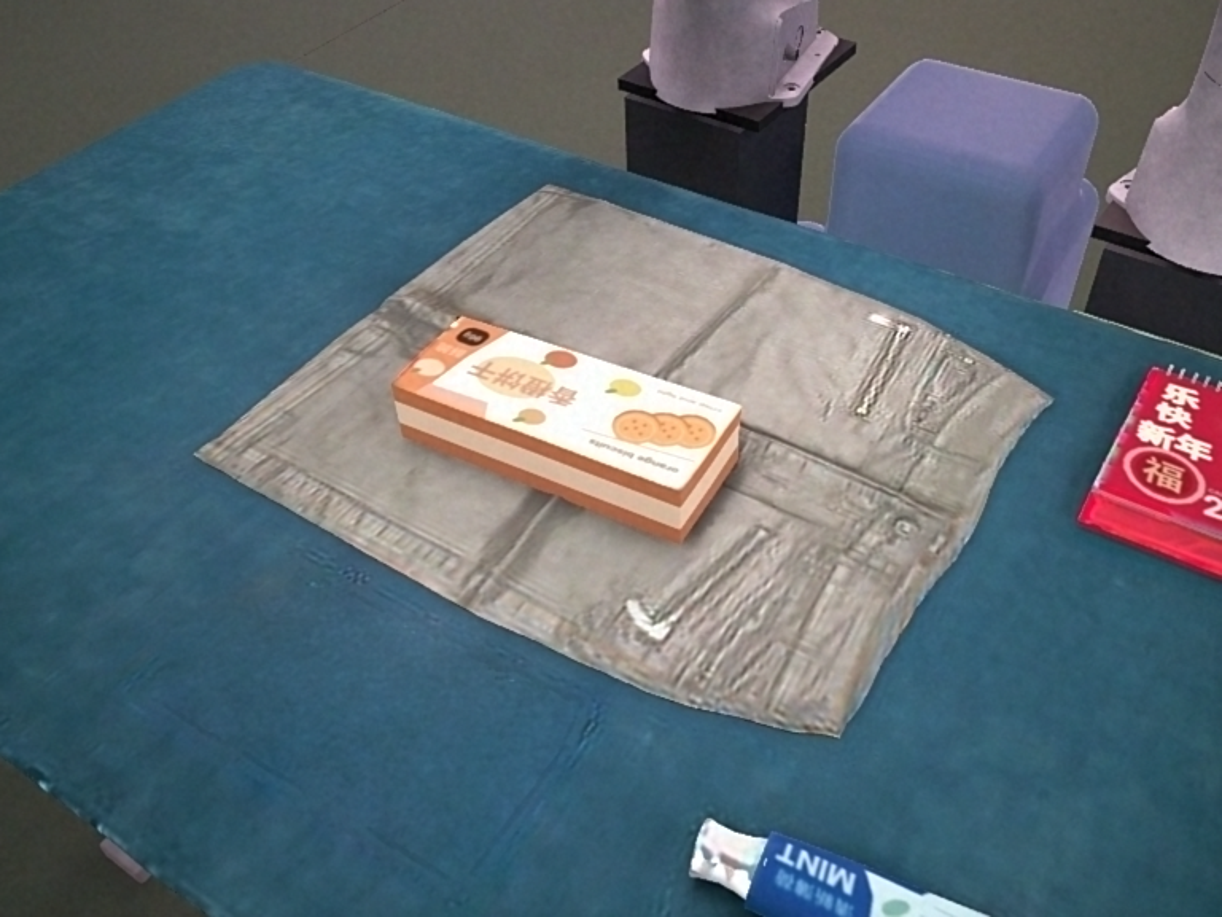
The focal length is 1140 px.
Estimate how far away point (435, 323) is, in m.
0.918
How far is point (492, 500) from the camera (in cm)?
77.7
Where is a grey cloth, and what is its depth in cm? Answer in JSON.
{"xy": [901, 454], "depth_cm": 79.3}
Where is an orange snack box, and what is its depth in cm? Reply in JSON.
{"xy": [661, 430], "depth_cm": 74.6}
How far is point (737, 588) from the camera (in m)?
0.715
